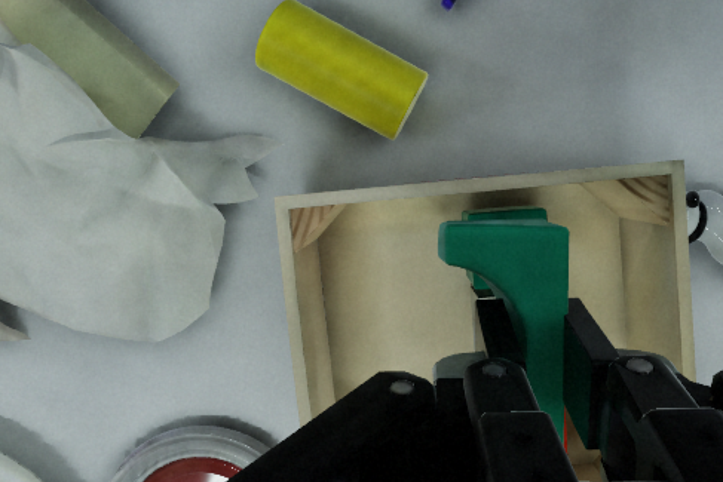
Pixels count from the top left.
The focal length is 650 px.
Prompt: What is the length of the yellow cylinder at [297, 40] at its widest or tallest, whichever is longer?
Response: 6.1 centimeters.

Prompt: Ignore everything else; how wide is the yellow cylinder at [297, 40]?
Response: 2.8 centimeters.

